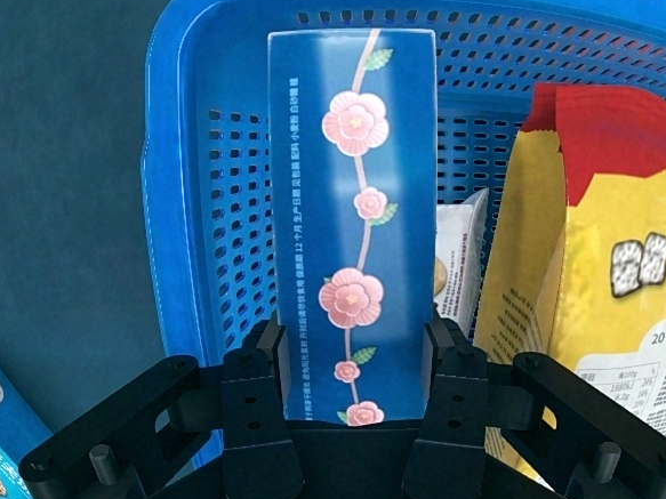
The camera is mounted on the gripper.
- What is the depth value of the long blue box near (368, 223) in cm? Roughly is fine. Return JSON.
- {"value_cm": 13}
- how far the spot at (83, 187) from the spot at (432, 375)
Give it in cm. Roughly is fine. Return JSON.
- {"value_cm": 24}
- From where the camera stands, is the spot at (432, 375) or the spot at (163, 316) closer? Return JSON.
- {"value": "spot at (432, 375)"}
- Range to the spot at (83, 187) in cm? Roughly is fine. Return JSON.
- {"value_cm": 24}
- am i right that the spot at (552, 176) is further from camera than the spot at (123, 99)
Return JSON.
- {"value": false}
